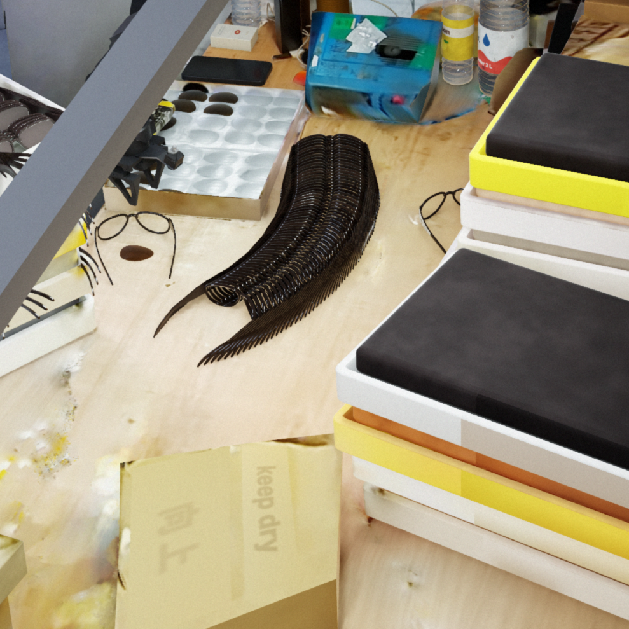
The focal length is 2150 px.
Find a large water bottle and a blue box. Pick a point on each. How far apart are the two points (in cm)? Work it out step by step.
Large water bottle: pixel (495, 2), depth ≈ 408.2 cm
Blue box: pixel (387, 62), depth ≈ 413.5 cm
Offset in the image plane ≈ 22.9 cm
Depth offset = 413.5 − 408.2 = 5.3 cm
Straight-line distance = √(offset in the image plane² + depth offset²) = √(22.9² + 5.3²) = 23.5 cm
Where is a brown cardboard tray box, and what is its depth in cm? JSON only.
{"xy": [148, 200], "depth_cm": 392.0}
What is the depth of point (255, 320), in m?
3.58
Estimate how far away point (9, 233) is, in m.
1.86
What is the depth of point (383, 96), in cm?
410.8
